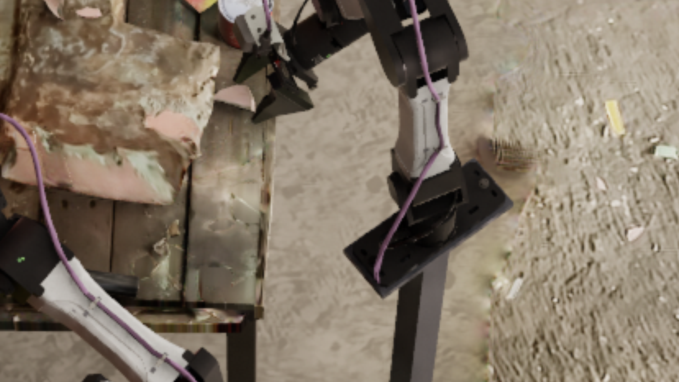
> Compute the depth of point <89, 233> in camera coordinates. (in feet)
In this image, the depth of point <89, 233> is roughly 13.7 feet.
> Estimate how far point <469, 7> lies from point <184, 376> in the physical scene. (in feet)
The straight-line distance between point <184, 376> and point <469, 7> is 5.2 feet.
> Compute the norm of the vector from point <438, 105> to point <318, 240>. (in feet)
Going straight from point <438, 105> to point <318, 240> covers 3.3 feet.
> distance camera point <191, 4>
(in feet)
In this image, the depth of point <191, 4> is roughly 14.1 feet.
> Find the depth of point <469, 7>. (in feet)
The range from the camera to point <469, 7> is 16.7 feet.
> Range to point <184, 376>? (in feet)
The estimated depth of point <184, 376> from the camera is 11.9 feet.
